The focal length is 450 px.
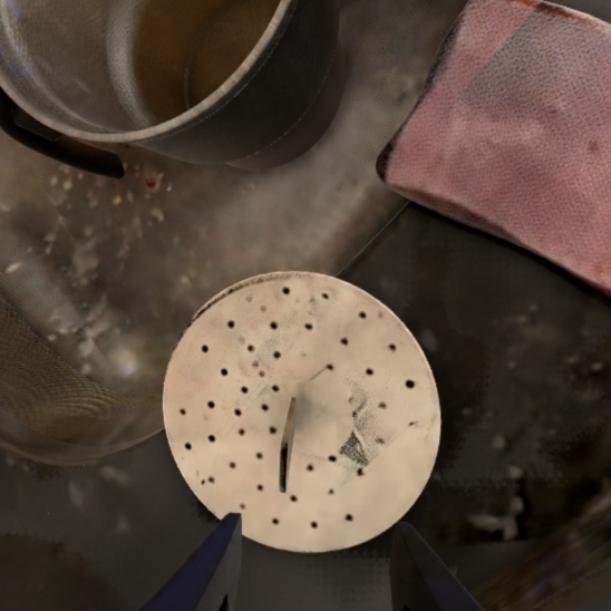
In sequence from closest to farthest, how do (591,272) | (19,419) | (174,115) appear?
(591,272) < (19,419) < (174,115)

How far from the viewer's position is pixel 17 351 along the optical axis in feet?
0.956

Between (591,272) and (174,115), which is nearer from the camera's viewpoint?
(591,272)

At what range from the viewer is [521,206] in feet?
0.464

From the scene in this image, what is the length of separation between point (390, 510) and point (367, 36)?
262 mm

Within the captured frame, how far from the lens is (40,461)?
8.88 inches

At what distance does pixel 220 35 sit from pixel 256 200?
0.110 meters

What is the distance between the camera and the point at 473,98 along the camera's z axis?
14.3 cm

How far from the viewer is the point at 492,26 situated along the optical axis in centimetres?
13.9

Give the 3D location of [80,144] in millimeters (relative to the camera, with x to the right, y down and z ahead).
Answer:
(-134, -96, 270)

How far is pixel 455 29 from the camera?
14.3cm

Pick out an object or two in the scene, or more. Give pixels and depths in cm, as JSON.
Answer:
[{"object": "pink sponge", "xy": [584, 109], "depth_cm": 13.5}, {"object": "perforated steamer disc", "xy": [323, 411], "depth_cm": 18.3}]

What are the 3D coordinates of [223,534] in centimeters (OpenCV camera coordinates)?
(-1.6, 4.4, 8.7)

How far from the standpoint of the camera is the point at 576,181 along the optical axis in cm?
13.7

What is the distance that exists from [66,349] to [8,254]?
0.281 ft

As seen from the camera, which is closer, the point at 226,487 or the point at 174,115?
the point at 226,487

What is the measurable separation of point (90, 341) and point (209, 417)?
0.170 meters

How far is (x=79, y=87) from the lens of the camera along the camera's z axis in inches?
8.60
